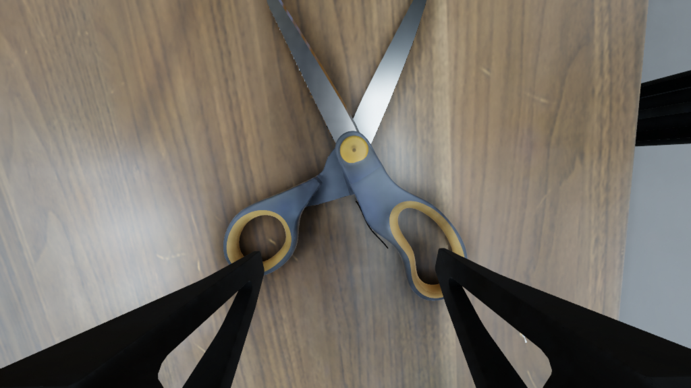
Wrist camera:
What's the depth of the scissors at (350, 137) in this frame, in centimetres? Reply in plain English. The scissors at (350, 137) sits 12.0 cm from the camera.
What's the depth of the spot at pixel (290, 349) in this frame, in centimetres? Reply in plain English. The spot at pixel (290, 349) sits 15.6 cm from the camera.
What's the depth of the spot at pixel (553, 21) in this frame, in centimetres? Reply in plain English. The spot at pixel (553, 21) sits 12.2 cm from the camera.
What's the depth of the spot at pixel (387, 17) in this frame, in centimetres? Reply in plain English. The spot at pixel (387, 17) sits 12.3 cm from the camera.
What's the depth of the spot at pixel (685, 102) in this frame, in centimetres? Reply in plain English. The spot at pixel (685, 102) sits 31.2 cm from the camera.
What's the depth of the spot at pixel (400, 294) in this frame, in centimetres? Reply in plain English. The spot at pixel (400, 294) sits 14.8 cm from the camera.
